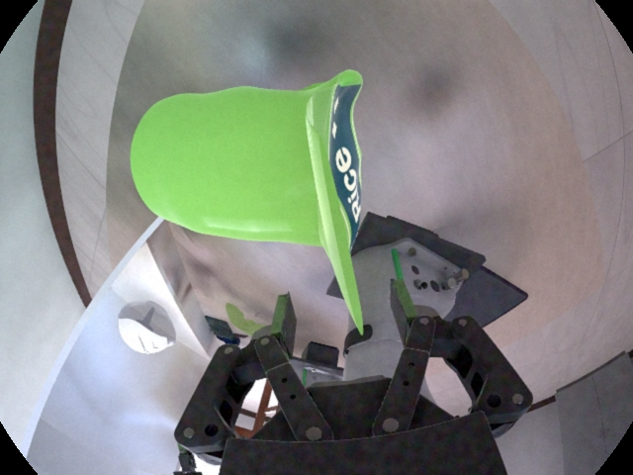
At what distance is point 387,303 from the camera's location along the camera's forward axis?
32.4 centimetres

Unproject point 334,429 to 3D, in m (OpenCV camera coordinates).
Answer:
(0.006, 0.068, 0.071)

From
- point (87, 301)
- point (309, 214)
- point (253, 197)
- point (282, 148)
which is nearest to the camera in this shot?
point (282, 148)

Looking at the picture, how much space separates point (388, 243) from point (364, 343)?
0.16m

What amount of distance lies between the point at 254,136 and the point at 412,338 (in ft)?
0.83

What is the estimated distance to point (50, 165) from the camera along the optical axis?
0.48 meters

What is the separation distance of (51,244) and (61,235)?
0.07 metres

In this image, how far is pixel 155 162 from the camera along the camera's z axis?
0.28 m

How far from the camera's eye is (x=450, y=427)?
0.099 ft

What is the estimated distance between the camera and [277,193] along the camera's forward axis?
0.28 metres

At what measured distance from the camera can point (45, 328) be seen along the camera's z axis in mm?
724

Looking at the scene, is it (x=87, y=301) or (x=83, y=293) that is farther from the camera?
(x=87, y=301)

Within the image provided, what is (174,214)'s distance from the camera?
31.8 centimetres

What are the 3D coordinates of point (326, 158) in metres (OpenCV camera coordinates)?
(0.004, -0.034, 0.104)

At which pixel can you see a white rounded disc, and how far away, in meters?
[149, 318], 0.617 meters

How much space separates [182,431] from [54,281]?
142.1cm

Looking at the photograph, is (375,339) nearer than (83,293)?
Yes

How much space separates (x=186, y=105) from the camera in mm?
286
